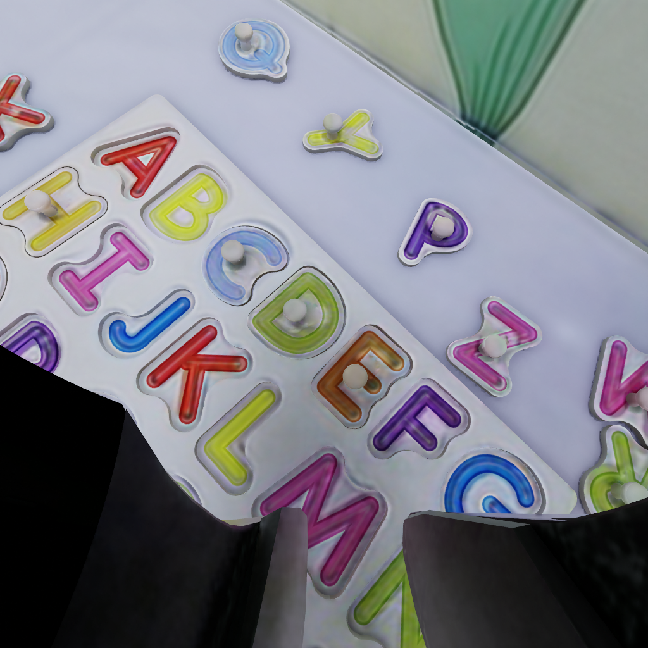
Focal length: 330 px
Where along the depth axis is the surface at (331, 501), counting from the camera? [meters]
It's about 0.147 meters away.
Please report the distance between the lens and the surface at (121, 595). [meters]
The surface at (121, 595) sits about 0.015 meters away.
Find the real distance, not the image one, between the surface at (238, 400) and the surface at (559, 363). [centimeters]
About 16.0 centimeters apart.
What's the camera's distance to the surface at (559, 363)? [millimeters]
I'd say 169 millimeters.
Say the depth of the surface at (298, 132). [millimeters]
The surface at (298, 132) sits about 198 millimeters away.
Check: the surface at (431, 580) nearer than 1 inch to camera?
No.
